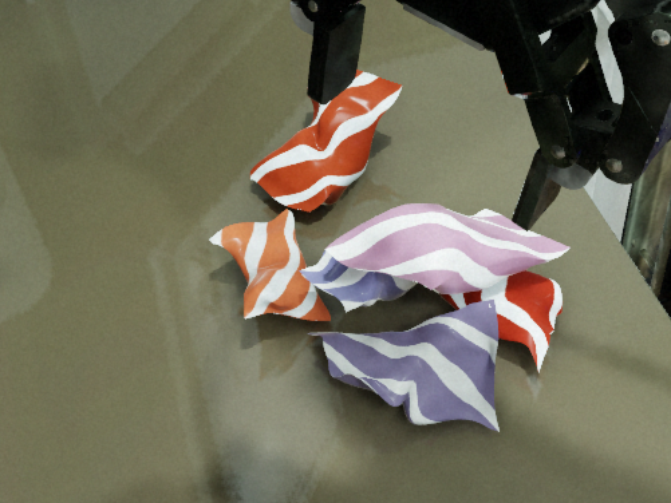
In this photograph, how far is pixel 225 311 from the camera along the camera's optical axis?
0.661 meters

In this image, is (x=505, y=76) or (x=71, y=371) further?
(x=71, y=371)

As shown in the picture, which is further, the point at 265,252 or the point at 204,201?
the point at 204,201

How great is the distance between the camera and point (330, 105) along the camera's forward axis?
71.8 cm

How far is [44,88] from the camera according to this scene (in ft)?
2.752

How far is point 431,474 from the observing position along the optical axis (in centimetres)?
57.0

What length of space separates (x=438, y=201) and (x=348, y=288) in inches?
5.59

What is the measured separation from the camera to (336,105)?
0.715 meters

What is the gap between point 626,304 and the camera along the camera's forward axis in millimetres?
641

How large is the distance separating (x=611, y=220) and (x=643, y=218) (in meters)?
0.053

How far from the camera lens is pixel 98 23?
0.898 m

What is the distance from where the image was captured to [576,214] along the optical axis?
697 mm

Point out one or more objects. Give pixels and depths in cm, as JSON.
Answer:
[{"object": "purple striped snack packet", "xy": [460, 380], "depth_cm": 58.1}]

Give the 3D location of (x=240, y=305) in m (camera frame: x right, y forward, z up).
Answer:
(-0.062, 0.663, -0.036)

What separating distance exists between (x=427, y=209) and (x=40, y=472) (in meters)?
0.275

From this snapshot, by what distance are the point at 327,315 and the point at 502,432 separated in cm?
13.4

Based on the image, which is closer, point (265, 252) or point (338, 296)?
point (338, 296)

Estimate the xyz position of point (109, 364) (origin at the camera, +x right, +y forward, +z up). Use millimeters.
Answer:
(-144, 638, -72)
